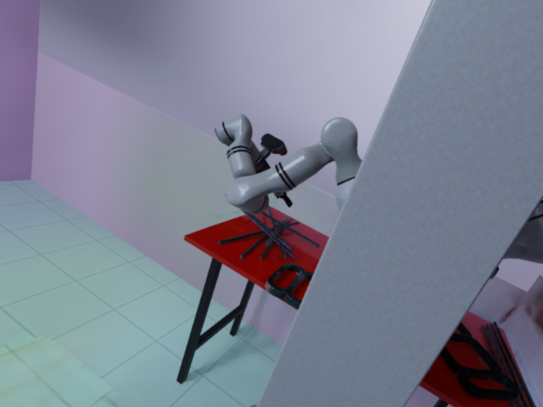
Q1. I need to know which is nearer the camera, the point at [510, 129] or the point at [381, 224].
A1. The point at [510, 129].

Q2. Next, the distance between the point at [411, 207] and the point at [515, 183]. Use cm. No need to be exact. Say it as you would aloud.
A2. Thirteen centimetres.

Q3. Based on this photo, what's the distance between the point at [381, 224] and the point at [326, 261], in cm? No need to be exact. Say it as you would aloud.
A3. Eleven centimetres.

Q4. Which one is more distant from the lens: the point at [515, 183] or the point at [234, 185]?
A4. The point at [234, 185].

